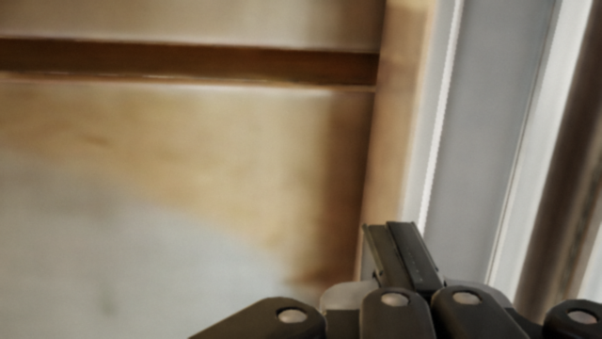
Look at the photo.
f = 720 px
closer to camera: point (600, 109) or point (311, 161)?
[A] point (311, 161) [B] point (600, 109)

B

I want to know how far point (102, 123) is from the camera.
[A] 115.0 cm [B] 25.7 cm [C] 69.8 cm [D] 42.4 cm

B

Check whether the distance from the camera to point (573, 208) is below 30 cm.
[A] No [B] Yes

B

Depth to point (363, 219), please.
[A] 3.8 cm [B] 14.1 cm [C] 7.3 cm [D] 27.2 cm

D

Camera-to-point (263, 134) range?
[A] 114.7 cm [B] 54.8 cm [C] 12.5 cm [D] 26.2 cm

D

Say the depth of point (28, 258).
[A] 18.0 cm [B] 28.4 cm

B

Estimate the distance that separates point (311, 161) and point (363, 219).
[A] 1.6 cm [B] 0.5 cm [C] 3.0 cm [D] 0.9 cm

C

